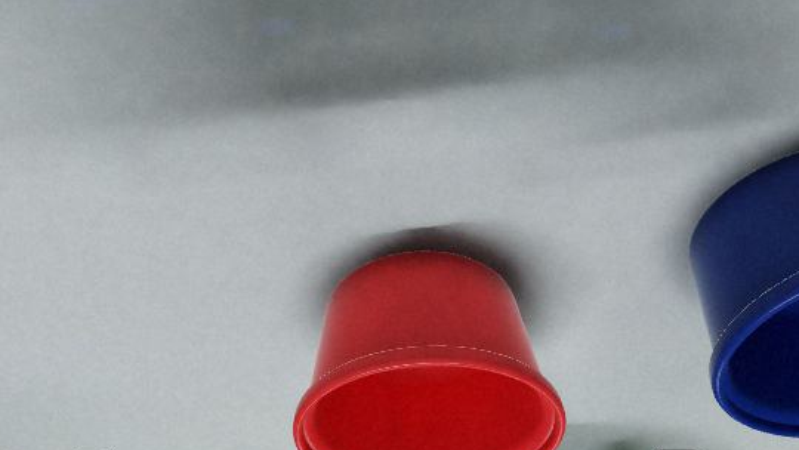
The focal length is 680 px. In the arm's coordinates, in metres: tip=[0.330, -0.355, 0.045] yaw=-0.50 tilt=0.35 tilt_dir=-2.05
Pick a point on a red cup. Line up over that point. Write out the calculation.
Red cup: pixel (450, 342)
Where the gripper would land: (380, 186)
Gap right in the image ≈ 0.016 m
Gap up in the image ≈ -0.021 m
Image right, in the arm's axes = (cos(yaw), sin(yaw)) = (cos(-0.50), sin(-0.50)) = (0.878, -0.479)
Image up, in the arm's axes = (-sin(yaw), cos(yaw)) = (0.479, 0.878)
Move = gap right * image right + gap up * image up = 0.016 * (0.878, -0.479) + (-0.021) * (0.479, 0.878) = (0.004, -0.026) m
Target = tip + move = (0.330, -0.355) + (0.004, -0.026) = (0.334, -0.381) m
Length of the move = sqrt(0.004^2 + (-0.026)^2) = 0.026 m
Lined up already (within 0.02 m)? 0.026 >= 0.02, so no
